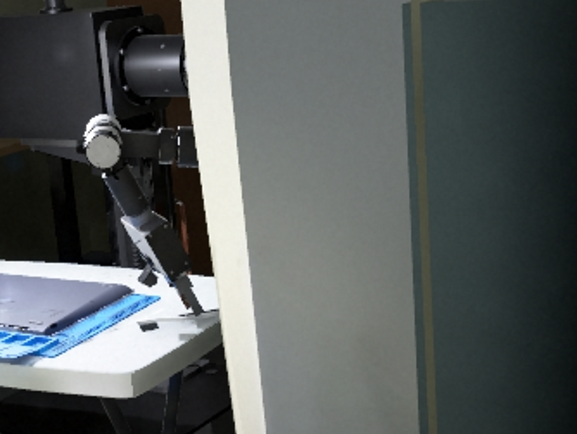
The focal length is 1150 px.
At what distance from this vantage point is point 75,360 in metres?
1.702

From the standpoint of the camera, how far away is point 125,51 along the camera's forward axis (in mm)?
2229

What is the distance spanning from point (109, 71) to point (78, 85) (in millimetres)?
100

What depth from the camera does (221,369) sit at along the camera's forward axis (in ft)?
9.089

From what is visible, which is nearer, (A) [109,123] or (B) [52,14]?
(A) [109,123]

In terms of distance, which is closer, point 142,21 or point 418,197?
point 418,197

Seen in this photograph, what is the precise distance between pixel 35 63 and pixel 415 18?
1244 millimetres

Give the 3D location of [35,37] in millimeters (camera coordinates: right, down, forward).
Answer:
(-510, -363, 2311)

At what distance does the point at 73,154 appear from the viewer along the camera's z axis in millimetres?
2521

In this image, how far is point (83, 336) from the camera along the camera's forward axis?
1.801 metres

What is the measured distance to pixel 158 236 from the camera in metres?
1.724

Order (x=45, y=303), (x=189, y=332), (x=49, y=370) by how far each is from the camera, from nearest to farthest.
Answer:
(x=49, y=370)
(x=189, y=332)
(x=45, y=303)

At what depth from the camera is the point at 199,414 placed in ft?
8.231

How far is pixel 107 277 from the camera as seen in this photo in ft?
7.004

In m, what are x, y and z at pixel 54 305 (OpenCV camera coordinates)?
(-0.391, 0.147, 1.906)

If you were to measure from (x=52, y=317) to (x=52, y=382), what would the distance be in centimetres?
18.4

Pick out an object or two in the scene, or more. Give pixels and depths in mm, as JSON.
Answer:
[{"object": "blue silicone repair mat", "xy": [66, 343], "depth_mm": 1768}]

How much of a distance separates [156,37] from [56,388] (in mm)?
821
